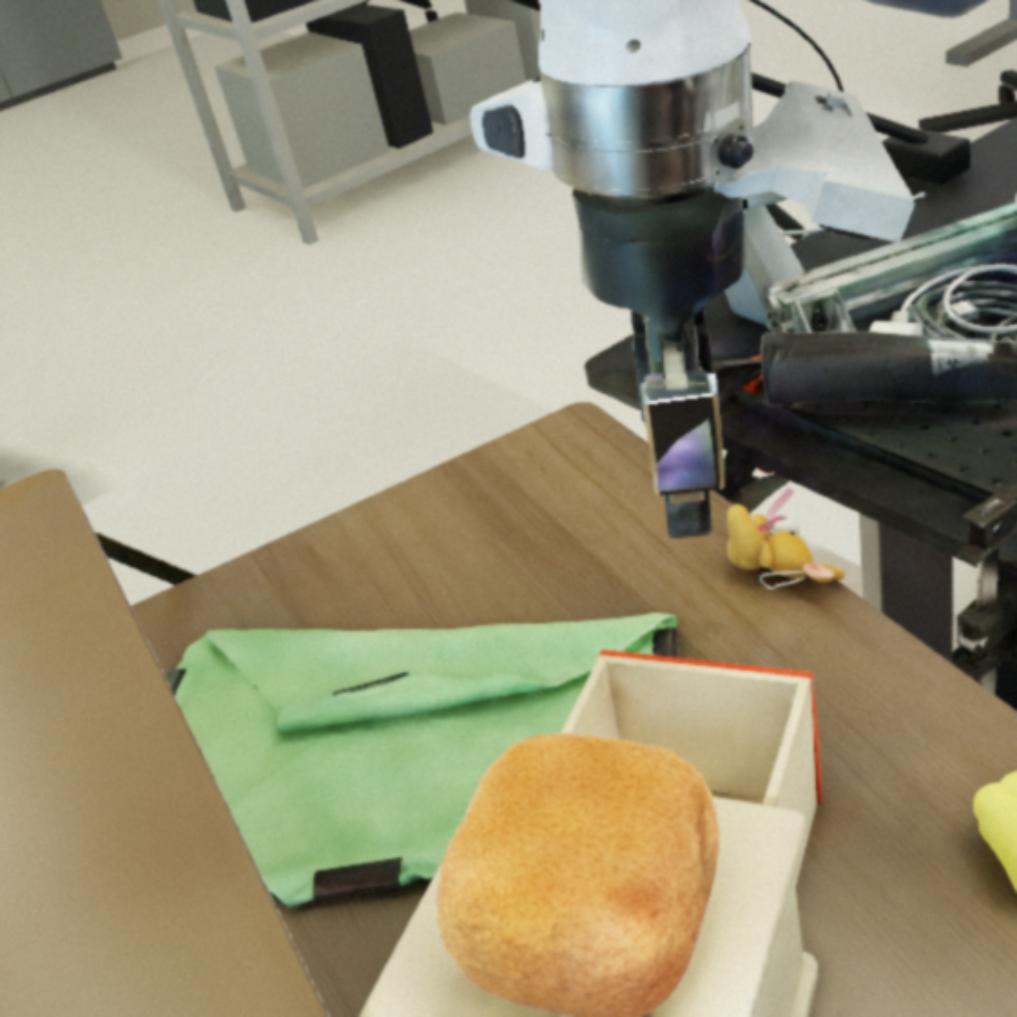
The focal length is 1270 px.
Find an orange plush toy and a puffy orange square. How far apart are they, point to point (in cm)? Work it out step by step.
Orange plush toy: pixel (782, 548), depth ≈ 81.4 cm
Puffy orange square: pixel (610, 918), depth ≈ 44.4 cm
Gap across the image ≈ 16.3 cm
Depth gap = 81.4 − 44.4 = 37.0 cm
Straight-line distance = √(gap across the image² + depth gap²) = √(16.3² + 37.0²) = 40.4 cm
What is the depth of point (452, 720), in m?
0.776
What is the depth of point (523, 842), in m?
0.470
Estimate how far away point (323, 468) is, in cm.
236.8
